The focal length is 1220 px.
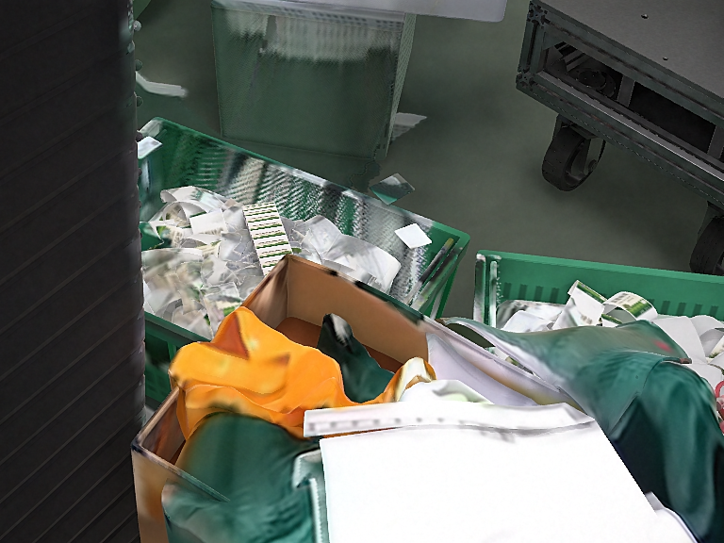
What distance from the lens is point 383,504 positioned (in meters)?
1.110

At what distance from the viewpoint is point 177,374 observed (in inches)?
47.72

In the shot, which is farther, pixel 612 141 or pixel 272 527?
pixel 612 141

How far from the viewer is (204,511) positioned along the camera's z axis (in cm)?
111.5

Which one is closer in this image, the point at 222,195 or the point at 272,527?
the point at 272,527

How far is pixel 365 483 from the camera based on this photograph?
1121 mm

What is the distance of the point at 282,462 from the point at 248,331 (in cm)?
15.9

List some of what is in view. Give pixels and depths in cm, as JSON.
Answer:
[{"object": "orange plastic bag", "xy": [251, 376], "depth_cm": 124.2}, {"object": "crate", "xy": [271, 95], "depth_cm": 226.5}]

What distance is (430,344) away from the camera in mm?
1303

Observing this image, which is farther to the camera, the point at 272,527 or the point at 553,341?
the point at 553,341

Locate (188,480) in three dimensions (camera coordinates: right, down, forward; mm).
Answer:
(-162, 195, 1139)

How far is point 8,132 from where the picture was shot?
0.869 metres

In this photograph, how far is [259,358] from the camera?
49.16 inches

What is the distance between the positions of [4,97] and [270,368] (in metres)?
0.482

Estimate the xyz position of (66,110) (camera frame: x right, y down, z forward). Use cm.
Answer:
(-22.0, -12.0, 90.9)

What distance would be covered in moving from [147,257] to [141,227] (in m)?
0.075

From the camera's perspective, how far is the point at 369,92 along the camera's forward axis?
87.61 inches

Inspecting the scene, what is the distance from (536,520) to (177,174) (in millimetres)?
1125
